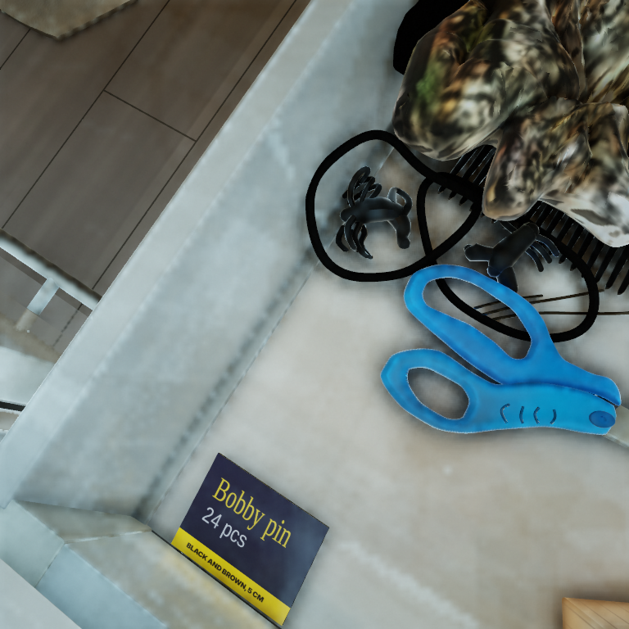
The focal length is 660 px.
Q1. Range to the hair tie at x=346, y=273 in centimetres? Roughly is fine. Number only.
A1. 26

Q2. What depth does the camera see the blue scissors at x=542, y=402 at in centimetres? Roughly is fine. Number only.
A2. 24

Q3. the camera and the spot at x=298, y=604 less than 10 centimeters apart? Reply YES or NO.
A3. NO

Q4. Okay, how far behind the spot at x=617, y=206 does the spot at x=458, y=3 sit in centimetres? Roughly is fine. Number only.
A4. 4

Q5. Depth to the bobby pin package at x=228, y=539, please. (in centimetres) Roughly is fine. Number only.
A5. 25

Q6. Roughly how far is the spot at x=298, y=604 from the bobby pin package at x=228, y=539 in the actual scene in centimetres? Roughly is fine. Number only.
A6. 4

Q7. Estimate how far from the lens the spot at x=355, y=341 is. (in centimetres) Roughly is fine. Number only.
A7. 27

